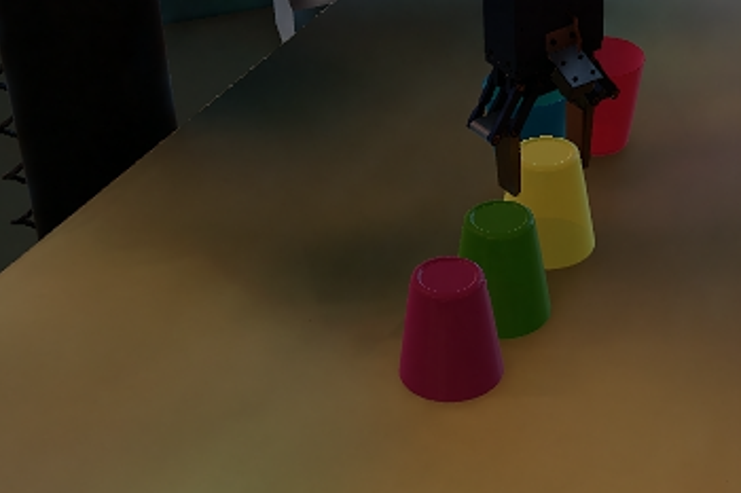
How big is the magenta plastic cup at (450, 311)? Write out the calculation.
Real size ~ 10.4 cm
Edges: (450, 256), (450, 401)
Size in the image = 401 - 256 = 145 px
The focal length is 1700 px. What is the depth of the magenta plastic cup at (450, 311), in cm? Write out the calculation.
Depth = focal length * real size / size in the image = 1700 * 10.4 / 145 = 121.9 cm
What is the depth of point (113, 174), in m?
1.653
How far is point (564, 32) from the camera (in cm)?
124.1
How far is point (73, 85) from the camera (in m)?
1.592
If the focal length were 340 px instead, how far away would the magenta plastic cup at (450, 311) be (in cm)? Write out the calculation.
Depth = focal length * real size / size in the image = 340 * 10.4 / 145 = 24.4 cm
